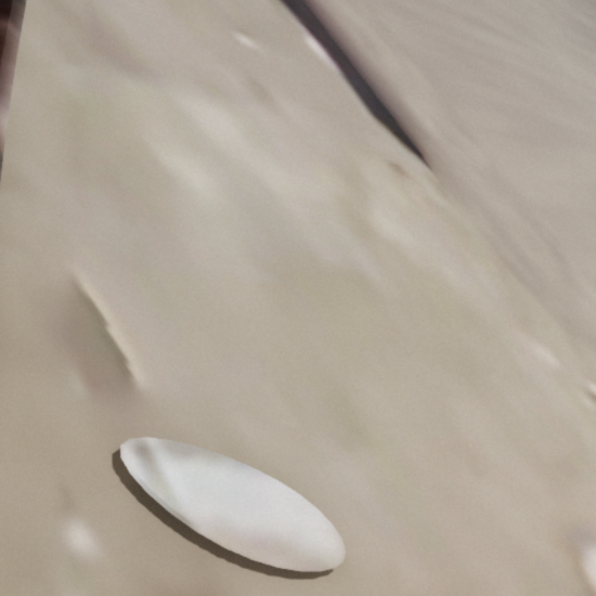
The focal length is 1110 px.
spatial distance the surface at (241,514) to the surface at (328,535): 19 millimetres
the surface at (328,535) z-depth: 182 millimetres
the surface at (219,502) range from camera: 169 millimetres
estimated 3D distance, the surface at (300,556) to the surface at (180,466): 24 millimetres
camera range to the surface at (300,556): 173 millimetres
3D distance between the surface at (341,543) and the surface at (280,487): 14 millimetres
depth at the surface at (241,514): 171 millimetres
